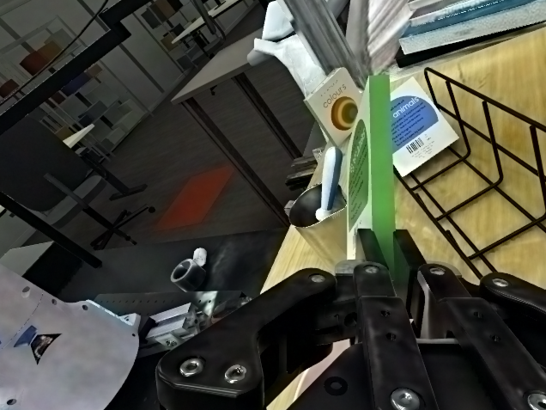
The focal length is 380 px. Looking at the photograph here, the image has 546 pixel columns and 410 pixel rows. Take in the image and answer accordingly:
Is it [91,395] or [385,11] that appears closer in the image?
[91,395]

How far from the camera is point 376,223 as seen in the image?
16.1 centimetres

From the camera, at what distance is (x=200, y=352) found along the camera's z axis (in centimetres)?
8.9

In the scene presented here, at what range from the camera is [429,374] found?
82mm

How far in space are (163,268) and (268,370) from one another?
0.771 metres

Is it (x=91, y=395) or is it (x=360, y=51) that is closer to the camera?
(x=91, y=395)

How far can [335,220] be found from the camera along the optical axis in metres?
0.392

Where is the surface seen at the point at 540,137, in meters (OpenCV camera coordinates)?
(0.305, -0.077, 0.388)

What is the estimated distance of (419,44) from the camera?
2.360 ft

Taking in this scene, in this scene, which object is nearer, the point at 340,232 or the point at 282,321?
the point at 282,321

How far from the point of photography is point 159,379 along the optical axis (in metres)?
0.084

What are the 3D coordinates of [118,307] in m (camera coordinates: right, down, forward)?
(-0.293, 0.199, 0.796)

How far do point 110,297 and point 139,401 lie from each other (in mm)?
334

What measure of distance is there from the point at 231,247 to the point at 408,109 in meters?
0.422

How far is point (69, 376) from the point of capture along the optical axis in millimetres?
494

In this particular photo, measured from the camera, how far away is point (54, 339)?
0.489m

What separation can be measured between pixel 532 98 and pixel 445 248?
24.4 cm
